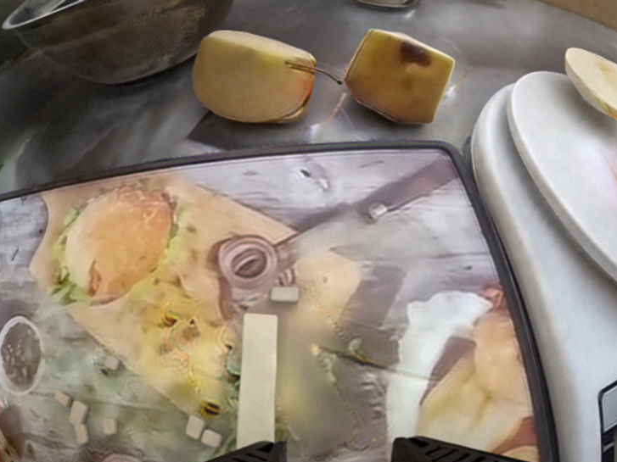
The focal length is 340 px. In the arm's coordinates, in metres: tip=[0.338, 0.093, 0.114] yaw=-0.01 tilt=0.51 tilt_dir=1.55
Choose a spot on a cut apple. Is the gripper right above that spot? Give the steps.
Cut apple: pixel (612, 93)
Where the gripper would land: (330, 439)
Error right in the picture: about 0.147 m
Error up in the picture: about 0.129 m
Picture right, in the arm's axes = (cos(yaw), sin(yaw)) = (cos(-0.01), sin(-0.01)) = (1.000, -0.010)
Picture up, in the arm's axes = (-sin(yaw), cos(yaw)) = (0.010, 1.000)
Move = error right * picture right + error up * picture up = 0.147 * (1.000, -0.010) + 0.129 * (0.010, 1.000) = (0.148, 0.128) m
Target = tip + move = (0.338, 0.093) + (0.148, 0.128) = (0.486, 0.221) m
Length of the move = sqrt(0.148^2 + 0.128^2) = 0.196 m
Lined up (within 0.02 m)? 0.196 >= 0.02, so no
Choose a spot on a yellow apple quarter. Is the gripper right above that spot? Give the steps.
Yellow apple quarter: pixel (222, 86)
Where the gripper would land: (330, 439)
Error right in the picture: about -0.048 m
Error up in the picture: about 0.148 m
Picture right, in the arm's axes = (cos(yaw), sin(yaw)) = (cos(-0.01), sin(-0.01)) = (1.000, -0.010)
Picture up, in the arm's axes = (-sin(yaw), cos(yaw)) = (0.010, 1.000)
Move = error right * picture right + error up * picture up = -0.048 * (1.000, -0.010) + 0.148 * (0.010, 1.000) = (-0.047, 0.148) m
Target = tip + move = (0.338, 0.093) + (-0.047, 0.148) = (0.291, 0.241) m
Length of the move = sqrt((-0.047)^2 + 0.148^2) = 0.155 m
Lined up (within 0.02 m)? 0.155 >= 0.02, so no
